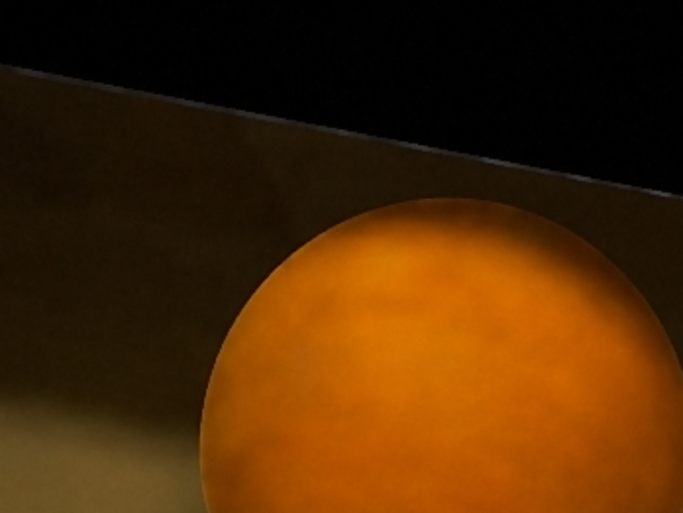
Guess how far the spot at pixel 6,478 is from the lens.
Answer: about 369 mm
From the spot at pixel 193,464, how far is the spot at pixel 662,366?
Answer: about 60 mm
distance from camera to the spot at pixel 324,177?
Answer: about 414 mm
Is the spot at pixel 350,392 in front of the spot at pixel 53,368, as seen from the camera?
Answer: yes
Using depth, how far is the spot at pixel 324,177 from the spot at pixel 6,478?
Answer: about 61 mm
